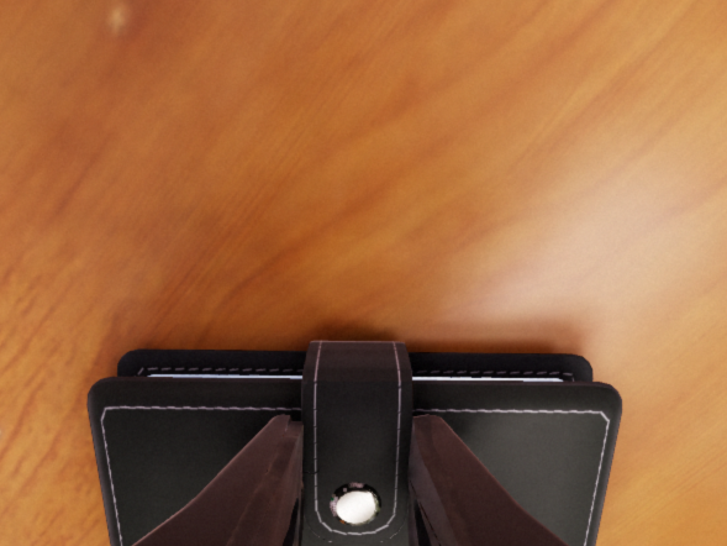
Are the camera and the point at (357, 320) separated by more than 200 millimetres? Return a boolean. False
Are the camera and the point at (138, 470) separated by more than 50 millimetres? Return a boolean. True
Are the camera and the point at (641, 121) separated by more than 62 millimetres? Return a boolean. True
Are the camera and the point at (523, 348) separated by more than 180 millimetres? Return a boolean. False
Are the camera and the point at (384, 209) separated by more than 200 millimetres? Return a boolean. False
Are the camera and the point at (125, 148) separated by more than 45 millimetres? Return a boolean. True
